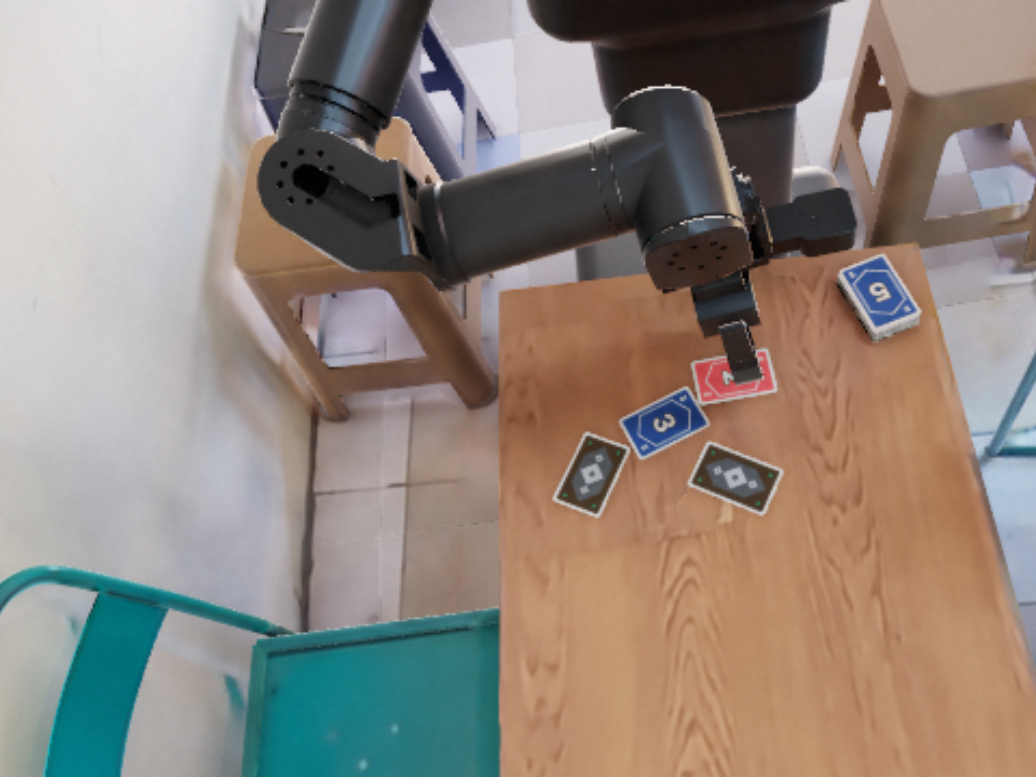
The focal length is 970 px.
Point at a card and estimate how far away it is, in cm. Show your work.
Location: (721, 471)
Edges: (697, 462), (774, 493)
Size in the image = sqrt((774 - 697)^2 + (493 - 462)^2) = 83 px
Real size ≈ 8.3 cm
Distance from the camera = focal length * real size / size in the image = 970 * 8.3 / 83 = 97.0 cm
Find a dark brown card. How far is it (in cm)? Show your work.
Location: (592, 495)
Edges: (575, 508), (607, 440)
Size in the image = sqrt((607 - 575)^2 + (508 - 440)^2) = 75 px
Real size ≈ 8.1 cm
Distance from the camera = focal length * real size / size in the image = 970 * 8.1 / 75 = 104.8 cm
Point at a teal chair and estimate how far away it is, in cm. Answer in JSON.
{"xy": [450, 704], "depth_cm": 119.3}
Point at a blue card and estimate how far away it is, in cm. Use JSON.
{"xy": [894, 307], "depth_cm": 102.1}
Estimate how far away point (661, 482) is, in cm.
99.7
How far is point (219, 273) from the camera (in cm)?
156.2
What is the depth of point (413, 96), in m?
1.706
